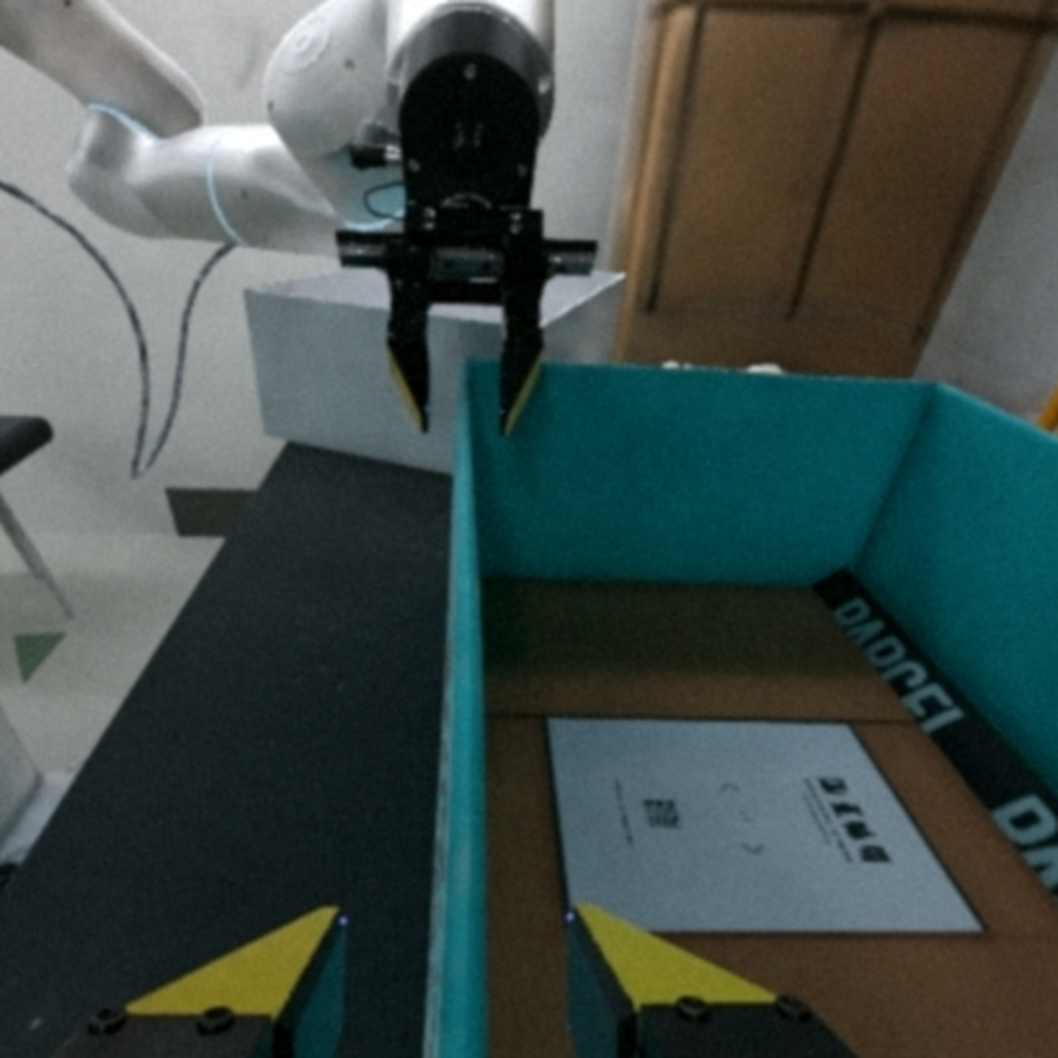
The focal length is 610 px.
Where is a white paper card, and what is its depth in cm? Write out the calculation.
Pixel: (625, 819)
Endpoints: (552, 823), (916, 823)
Size in pixels = 916 - 552 = 364 px
Real size ≈ 16.8 cm
Depth = focal length · real size / size in pixels = 610 · 16.8 / 364 = 28.2 cm
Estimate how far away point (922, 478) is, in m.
0.372
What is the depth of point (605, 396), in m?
0.360
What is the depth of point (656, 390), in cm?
35.9
